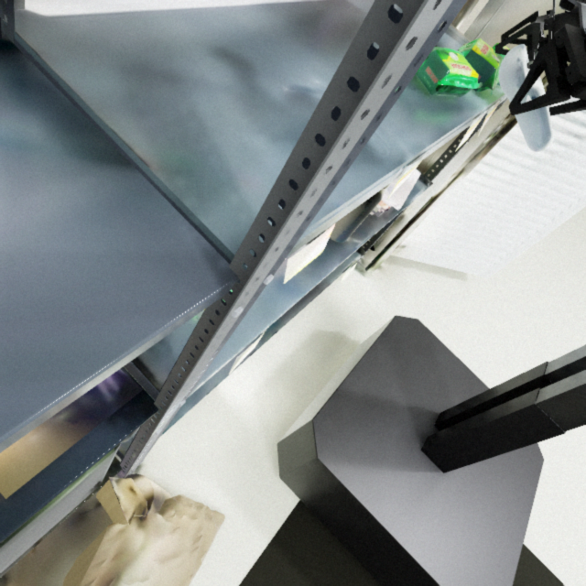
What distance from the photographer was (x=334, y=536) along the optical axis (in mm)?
1117

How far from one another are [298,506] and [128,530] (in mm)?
483

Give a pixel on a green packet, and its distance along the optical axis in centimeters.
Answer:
[439, 68], 80.7 centimeters

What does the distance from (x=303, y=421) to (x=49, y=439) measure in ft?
2.18

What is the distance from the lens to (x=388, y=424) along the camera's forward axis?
1.12 m

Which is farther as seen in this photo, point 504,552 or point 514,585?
point 514,585

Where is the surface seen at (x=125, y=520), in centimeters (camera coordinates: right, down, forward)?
(-30.2, 41.1, 79.0)

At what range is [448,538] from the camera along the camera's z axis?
3.337ft

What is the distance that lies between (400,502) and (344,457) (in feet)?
0.55

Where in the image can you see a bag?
(139, 552)

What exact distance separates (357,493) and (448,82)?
867mm

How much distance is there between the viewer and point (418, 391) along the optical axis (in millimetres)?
1224

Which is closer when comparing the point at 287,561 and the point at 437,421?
the point at 287,561

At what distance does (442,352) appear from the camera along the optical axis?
135.3cm

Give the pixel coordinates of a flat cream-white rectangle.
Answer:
[297,261]

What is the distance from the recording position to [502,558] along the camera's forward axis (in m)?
1.05

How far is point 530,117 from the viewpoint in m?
0.55

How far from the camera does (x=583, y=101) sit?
0.52 metres

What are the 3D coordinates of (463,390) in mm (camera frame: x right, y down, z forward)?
(509, 291, 1304)

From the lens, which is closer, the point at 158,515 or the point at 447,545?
the point at 158,515
